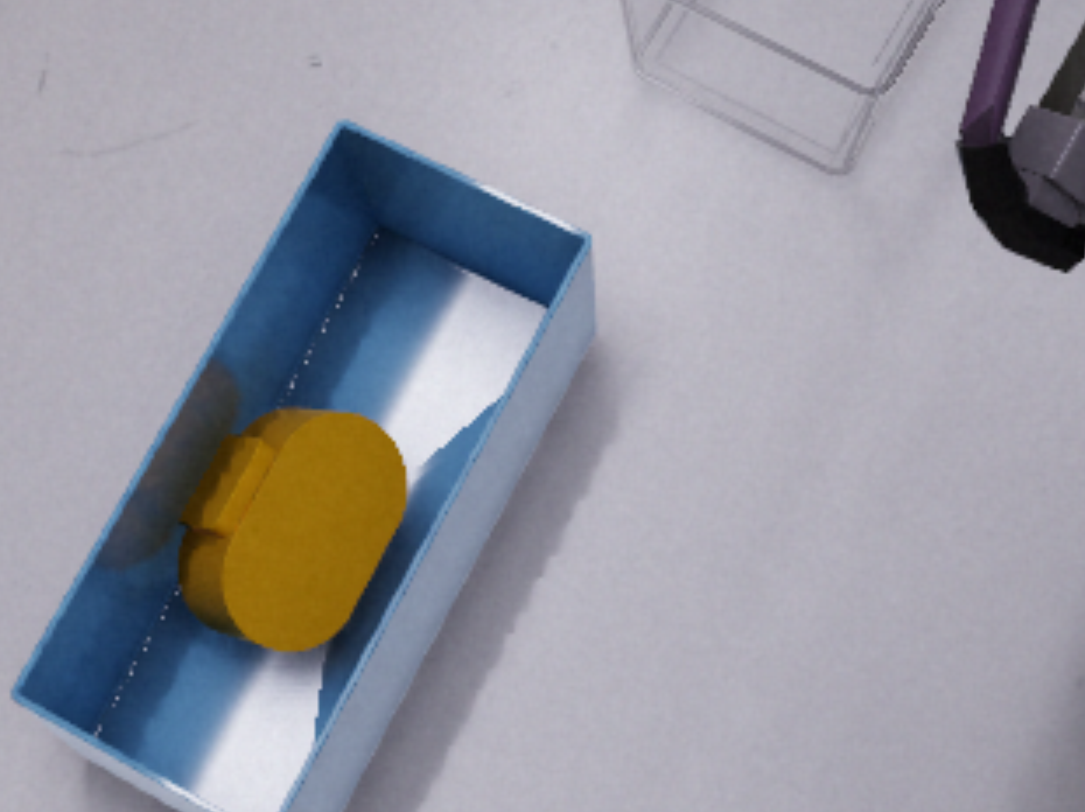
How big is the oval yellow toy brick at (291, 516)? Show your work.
True size ~ 6.3 cm
Edge pixels: (228, 636), (347, 413)
Apparent size = sqrt((347 - 228)**2 + (636 - 413)**2) = 253 px
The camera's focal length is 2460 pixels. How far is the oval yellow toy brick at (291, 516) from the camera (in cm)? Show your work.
Distance from the camera = focal length * true size / apparent size = 2460 * 6.3 / 253 = 61.3 cm
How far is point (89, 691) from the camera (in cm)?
63.0
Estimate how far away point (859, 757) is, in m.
0.623
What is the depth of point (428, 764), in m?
0.637
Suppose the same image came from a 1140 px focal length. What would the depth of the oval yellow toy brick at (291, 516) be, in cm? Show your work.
Distance from the camera = focal length * true size / apparent size = 1140 * 6.3 / 253 = 28.4 cm
